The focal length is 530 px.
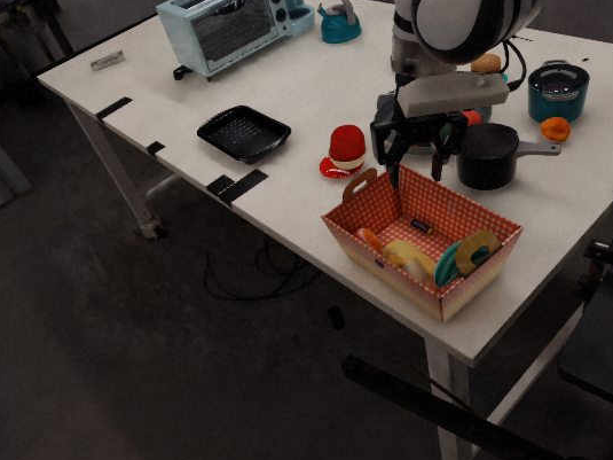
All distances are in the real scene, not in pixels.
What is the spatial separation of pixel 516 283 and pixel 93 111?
4.337ft

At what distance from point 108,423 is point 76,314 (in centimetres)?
55.4

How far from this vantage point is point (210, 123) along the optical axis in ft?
4.416

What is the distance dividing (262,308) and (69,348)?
28.91 inches

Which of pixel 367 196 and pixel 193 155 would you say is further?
pixel 193 155

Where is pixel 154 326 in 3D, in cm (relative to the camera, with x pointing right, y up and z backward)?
(-55.7, -35.3, -196.5)

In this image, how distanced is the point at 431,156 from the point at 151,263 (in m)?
1.473

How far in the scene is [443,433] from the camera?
1.034 metres

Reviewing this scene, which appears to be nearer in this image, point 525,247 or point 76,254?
point 525,247

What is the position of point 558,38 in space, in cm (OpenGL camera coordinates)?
(63.3, 48.0, -131.4)

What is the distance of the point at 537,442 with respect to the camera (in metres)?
1.361

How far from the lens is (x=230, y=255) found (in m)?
2.149

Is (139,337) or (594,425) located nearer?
(594,425)

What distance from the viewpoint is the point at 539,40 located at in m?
1.328

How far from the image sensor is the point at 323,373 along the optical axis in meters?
1.658

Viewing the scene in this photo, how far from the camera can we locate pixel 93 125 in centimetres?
193.4

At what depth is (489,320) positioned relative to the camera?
777 millimetres
